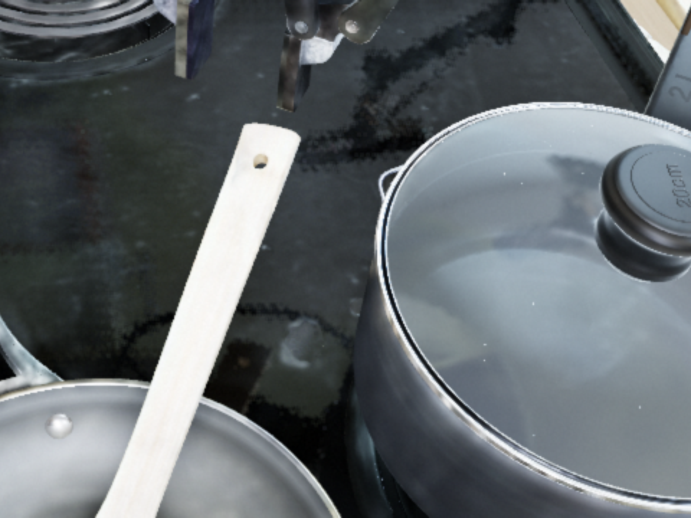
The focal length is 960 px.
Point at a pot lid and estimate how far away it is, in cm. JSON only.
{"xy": [540, 333], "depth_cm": 35.3}
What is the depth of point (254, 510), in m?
0.401
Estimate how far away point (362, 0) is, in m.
0.333
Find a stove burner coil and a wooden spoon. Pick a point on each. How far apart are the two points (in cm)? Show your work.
Stove burner coil: at (121, 13), depth ≈ 61.7 cm
Wooden spoon: at (225, 238), depth ≈ 42.4 cm
Offset in the image plane ≈ 16.9 cm
Depth offset = 61.7 - 42.4 = 19.3 cm
Total distance = √(offset in the image plane² + depth offset²) = √(16.9² + 19.3²) = 25.7 cm
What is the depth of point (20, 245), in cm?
51.2
